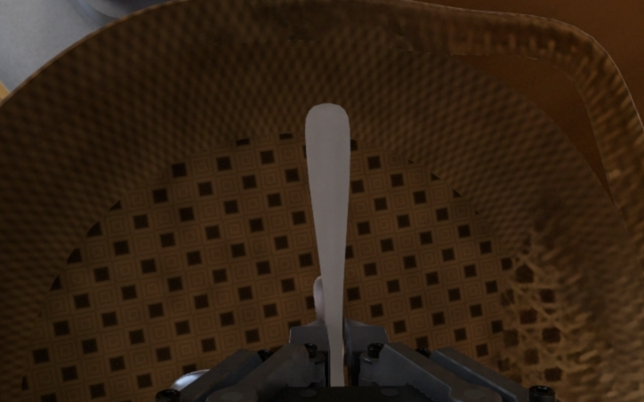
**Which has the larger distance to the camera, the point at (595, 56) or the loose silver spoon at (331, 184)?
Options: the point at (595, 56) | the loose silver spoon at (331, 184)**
the point at (595, 56)

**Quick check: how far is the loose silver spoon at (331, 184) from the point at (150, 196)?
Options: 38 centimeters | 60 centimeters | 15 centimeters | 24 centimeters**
15 centimeters

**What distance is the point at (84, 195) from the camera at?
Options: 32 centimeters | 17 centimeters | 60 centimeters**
32 centimeters

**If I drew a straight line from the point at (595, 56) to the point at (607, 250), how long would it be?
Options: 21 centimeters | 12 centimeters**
12 centimeters

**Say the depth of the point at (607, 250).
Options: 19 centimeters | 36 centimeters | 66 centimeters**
36 centimeters

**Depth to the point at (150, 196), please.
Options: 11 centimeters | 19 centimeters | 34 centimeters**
34 centimeters

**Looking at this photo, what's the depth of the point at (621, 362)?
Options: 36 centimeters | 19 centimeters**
36 centimeters

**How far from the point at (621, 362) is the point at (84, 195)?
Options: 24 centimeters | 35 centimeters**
35 centimeters

